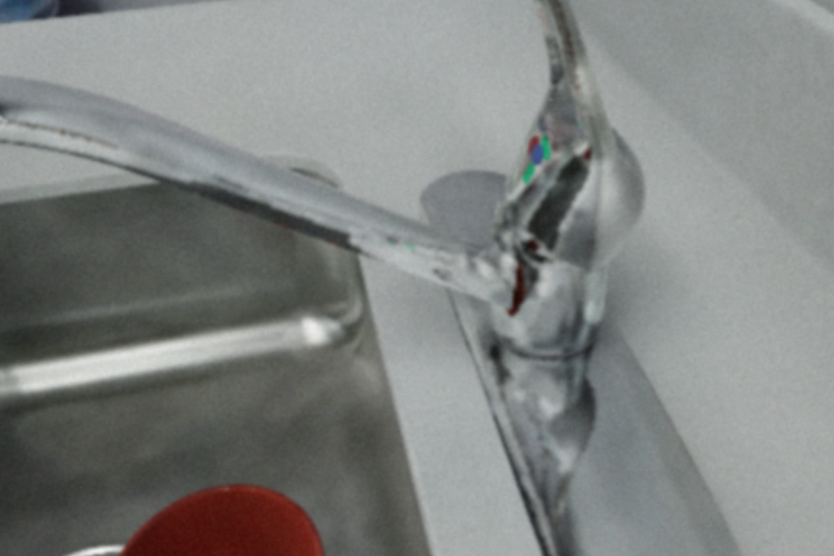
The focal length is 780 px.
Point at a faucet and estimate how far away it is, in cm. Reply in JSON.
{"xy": [656, 543], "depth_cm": 23.8}
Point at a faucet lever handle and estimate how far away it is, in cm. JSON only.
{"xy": [564, 183], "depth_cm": 24.1}
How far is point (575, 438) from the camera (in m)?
0.264
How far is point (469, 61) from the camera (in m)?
0.551
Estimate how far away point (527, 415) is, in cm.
27.3
